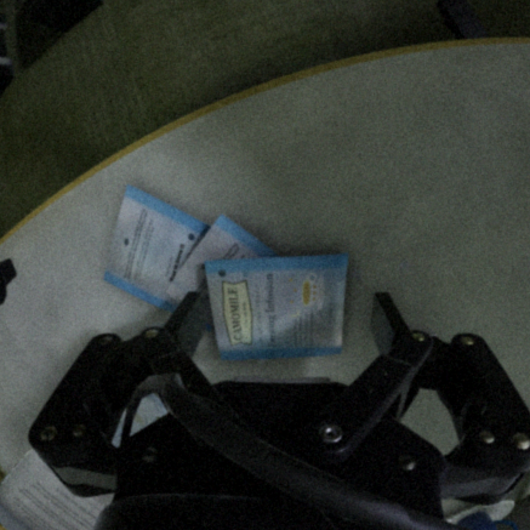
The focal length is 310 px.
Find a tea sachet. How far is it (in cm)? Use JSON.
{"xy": [267, 323], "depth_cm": 16.9}
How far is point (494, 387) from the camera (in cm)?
7.4
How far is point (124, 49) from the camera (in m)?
0.495
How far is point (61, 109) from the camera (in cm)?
53.8
